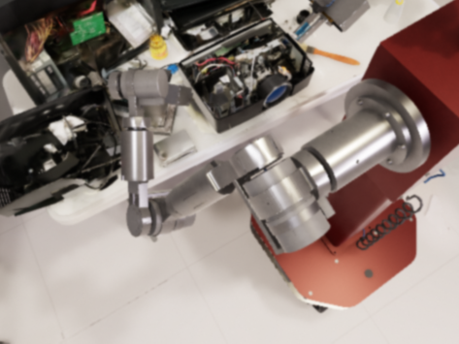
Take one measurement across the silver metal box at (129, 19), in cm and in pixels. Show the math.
True span: about 10.4 cm
Endpoints: (117, 30), (143, 8)
Span in pixels = sqrt((143 - 117)^2 + (30 - 8)^2) = 34 px
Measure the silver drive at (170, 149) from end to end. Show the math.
True span: about 10.1 cm
Endpoints: (157, 156), (191, 139)
Span in pixels = sqrt((191 - 157)^2 + (156 - 139)^2) = 38 px
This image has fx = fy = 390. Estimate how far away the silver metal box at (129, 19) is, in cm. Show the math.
Distance from the camera = focal length * true span / span in pixels = 390 * 10.4 / 34 = 119.3 cm
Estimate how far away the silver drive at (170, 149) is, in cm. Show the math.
Distance from the camera = focal length * true span / span in pixels = 390 * 10.1 / 38 = 103.7 cm
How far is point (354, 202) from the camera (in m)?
1.037
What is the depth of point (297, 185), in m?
0.524
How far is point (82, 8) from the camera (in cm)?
108.8
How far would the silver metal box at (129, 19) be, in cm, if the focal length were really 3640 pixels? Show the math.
Distance from the camera = focal length * true span / span in pixels = 3640 * 10.4 / 34 = 1113.4 cm
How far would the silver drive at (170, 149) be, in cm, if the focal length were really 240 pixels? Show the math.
Distance from the camera = focal length * true span / span in pixels = 240 * 10.1 / 38 = 63.8 cm
